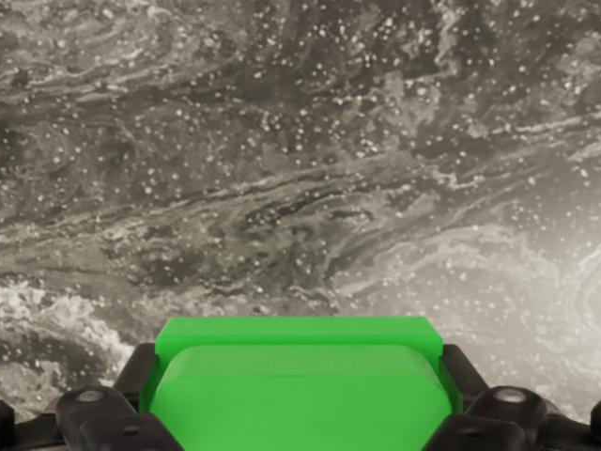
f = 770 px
The camera is separated from the surface at 84,427 by 11.2 cm.
The camera is separated from the surface at 539,168 by 25.1 cm.
The camera is separated from the surface at 200,372 by 15.1 cm.
The camera is separated from the surface at 318,273 by 25.6 cm.
